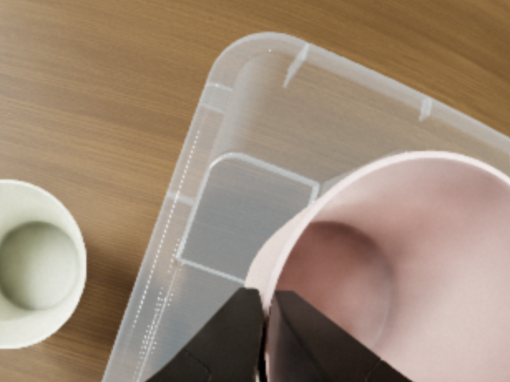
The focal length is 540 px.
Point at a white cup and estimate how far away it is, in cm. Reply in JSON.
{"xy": [25, 291], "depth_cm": 31.0}
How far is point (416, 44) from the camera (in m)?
0.36
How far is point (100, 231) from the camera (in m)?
0.32
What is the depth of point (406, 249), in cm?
16.9
